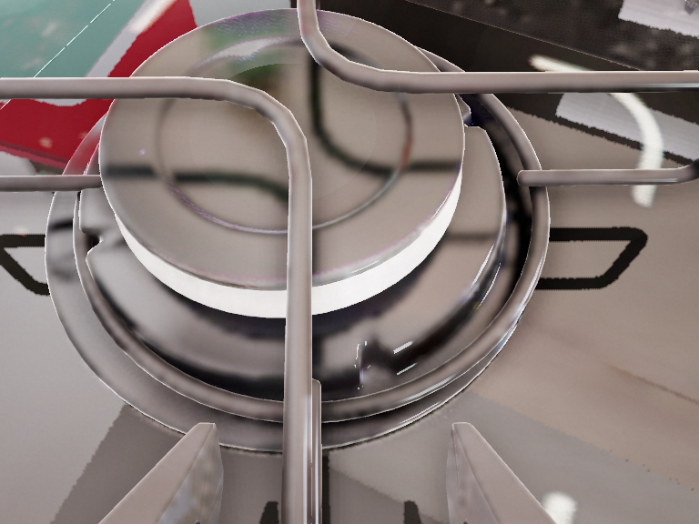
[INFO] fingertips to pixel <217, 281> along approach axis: 0.035 meters
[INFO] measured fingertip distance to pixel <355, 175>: 0.066 meters
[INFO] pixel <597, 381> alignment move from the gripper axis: 0.066 meters right and 0.023 meters down
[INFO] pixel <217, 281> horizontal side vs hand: left
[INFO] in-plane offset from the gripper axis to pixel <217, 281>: 0.026 meters left and 0.011 meters up
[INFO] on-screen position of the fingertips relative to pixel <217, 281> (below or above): below
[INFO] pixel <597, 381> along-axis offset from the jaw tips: 0.043 meters
